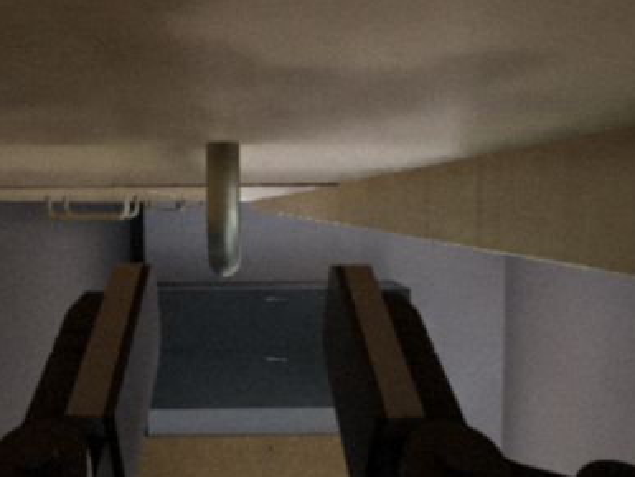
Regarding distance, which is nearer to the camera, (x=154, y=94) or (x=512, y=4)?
(x=512, y=4)

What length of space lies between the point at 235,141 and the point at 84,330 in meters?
0.054

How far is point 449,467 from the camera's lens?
0.234ft

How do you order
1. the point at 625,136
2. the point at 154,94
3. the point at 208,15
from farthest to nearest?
the point at 625,136 > the point at 154,94 > the point at 208,15

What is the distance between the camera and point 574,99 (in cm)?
8.6

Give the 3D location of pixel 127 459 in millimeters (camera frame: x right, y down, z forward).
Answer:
(-28, 32, 84)

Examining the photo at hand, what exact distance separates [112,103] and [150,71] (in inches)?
0.79

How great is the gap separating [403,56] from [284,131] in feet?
0.186

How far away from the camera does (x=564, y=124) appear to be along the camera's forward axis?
114 millimetres

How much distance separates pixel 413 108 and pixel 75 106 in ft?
0.158

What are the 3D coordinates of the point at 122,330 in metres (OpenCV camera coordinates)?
(-0.030, 0.014, 0.088)

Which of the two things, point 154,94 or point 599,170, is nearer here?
point 154,94

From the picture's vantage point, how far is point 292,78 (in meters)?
0.065

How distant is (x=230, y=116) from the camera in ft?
0.299

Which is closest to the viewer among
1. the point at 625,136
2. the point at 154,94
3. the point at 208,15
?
the point at 208,15

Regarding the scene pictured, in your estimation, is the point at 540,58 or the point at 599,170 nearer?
the point at 540,58

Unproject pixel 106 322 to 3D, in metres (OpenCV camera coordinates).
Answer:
(-0.033, 0.013, 0.089)

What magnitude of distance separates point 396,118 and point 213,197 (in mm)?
48

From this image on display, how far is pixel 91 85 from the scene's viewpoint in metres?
0.064

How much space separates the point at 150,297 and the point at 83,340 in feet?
0.051

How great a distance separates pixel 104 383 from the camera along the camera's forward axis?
0.079 m

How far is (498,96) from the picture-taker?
0.081 metres

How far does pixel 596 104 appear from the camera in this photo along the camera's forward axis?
0.299 ft
